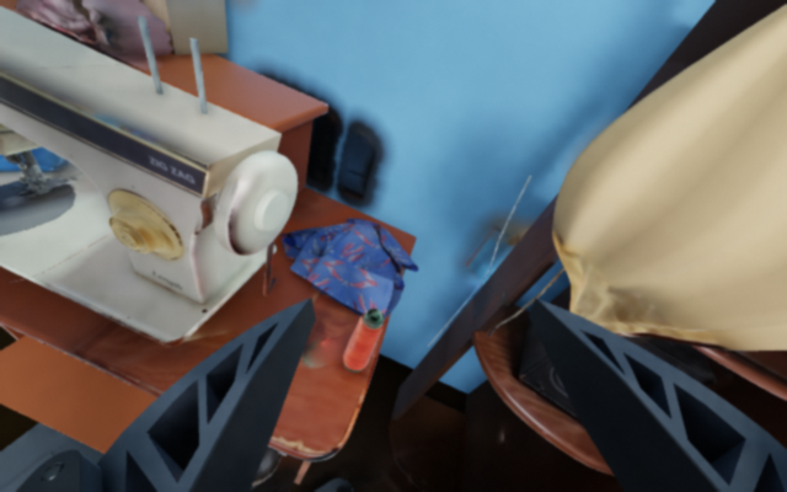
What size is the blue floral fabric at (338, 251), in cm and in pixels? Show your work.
Physical size ~ 23.0 cm
Endpoints: (302, 230), (403, 290)
Size in pixels = sqrt((403 - 302)**2 + (290 - 230)**2) = 117 px
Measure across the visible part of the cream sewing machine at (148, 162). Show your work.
Physical size ~ 27.9 cm
Endpoints: (148, 33), (148, 338)
Size in pixels = 338 - 33 = 305 px
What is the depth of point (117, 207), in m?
0.250
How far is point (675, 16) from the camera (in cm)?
40.5
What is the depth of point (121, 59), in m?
0.411
